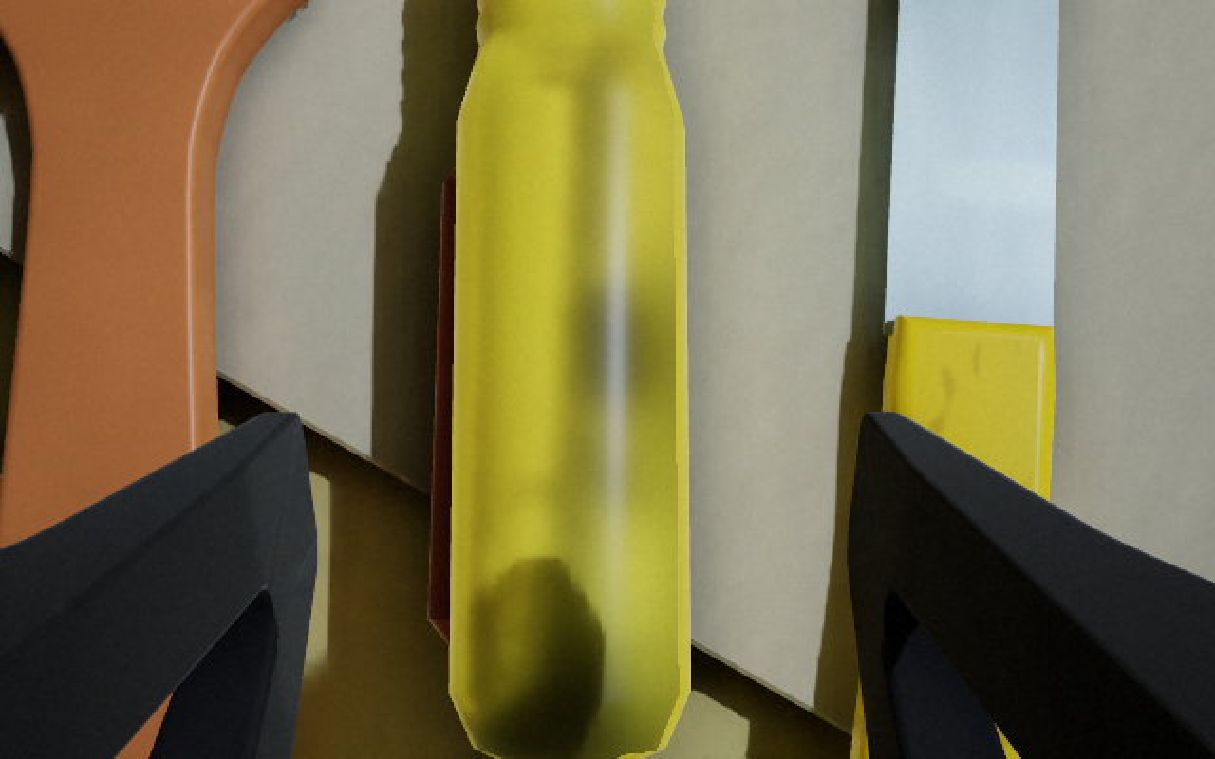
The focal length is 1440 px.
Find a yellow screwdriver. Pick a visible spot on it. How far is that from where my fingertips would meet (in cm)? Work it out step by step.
Where the fingertips would meet: at (582, 480), depth ≈ 11.4 cm
Yellow screwdriver: at (530, 501), depth ≈ 15.3 cm
Forward = object depth − fingertip depth = 15.3 − 11.4 = 3.9 cm
Right of the fingertips ≈ -0.6 cm
Down from the fingertips ≈ 0.5 cm
Total distance = √(forward² + right² + down²) = √(3.9² + (-0.6)² + 0.5²) = 4.0 cm
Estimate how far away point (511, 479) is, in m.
0.15
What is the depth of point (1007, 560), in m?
0.07
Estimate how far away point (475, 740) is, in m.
0.16
